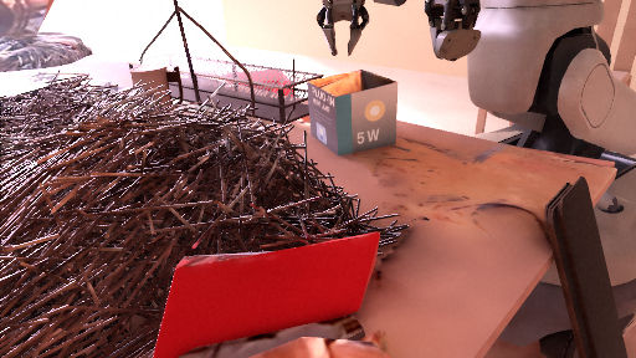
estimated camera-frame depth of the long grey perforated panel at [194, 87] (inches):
43.8
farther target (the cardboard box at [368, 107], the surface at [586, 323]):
cardboard box at [368, 107]
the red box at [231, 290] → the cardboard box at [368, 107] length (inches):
18.9
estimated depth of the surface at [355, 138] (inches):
31.8
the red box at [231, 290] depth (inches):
15.9
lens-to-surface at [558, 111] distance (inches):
33.3
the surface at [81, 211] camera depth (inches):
17.1
